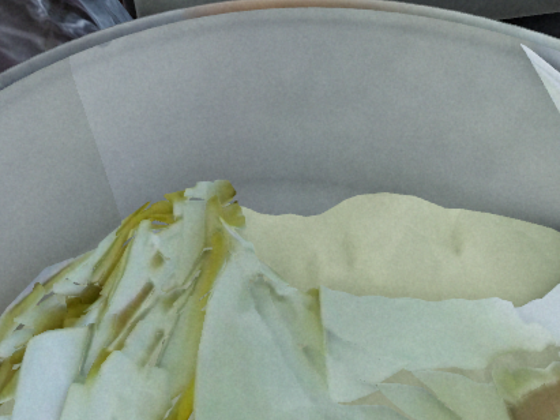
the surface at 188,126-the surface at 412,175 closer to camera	surface at 188,126
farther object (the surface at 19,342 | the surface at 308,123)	surface at 308,123
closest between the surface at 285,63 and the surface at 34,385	surface at 34,385
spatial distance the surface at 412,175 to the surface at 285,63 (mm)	156
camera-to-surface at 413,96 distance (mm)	398
